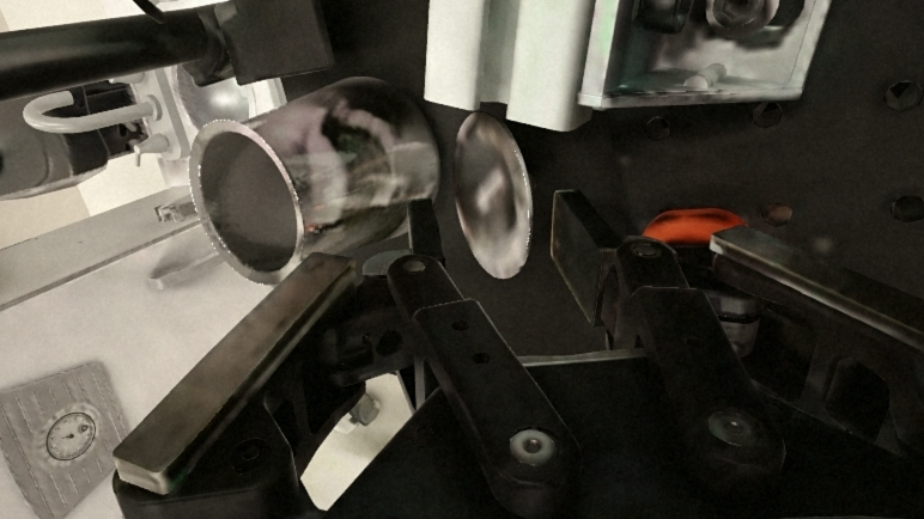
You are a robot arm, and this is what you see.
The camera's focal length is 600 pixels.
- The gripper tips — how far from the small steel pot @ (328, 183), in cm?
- Approximately 5.1 cm.
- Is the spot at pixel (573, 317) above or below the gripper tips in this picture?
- Below.
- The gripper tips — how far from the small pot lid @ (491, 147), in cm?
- Approximately 2.7 cm.
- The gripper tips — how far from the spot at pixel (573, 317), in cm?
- Approximately 5.9 cm.
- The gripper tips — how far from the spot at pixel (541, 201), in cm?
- Approximately 3.5 cm.
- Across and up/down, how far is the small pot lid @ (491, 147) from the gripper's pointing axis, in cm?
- Right: 0.2 cm; up: 1.7 cm.
